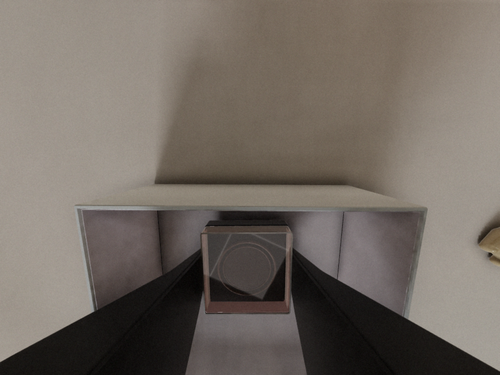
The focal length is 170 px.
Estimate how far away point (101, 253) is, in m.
0.07
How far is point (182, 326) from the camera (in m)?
0.06
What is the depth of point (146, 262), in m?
0.09
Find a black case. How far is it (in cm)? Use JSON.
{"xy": [237, 272], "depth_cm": 8.2}
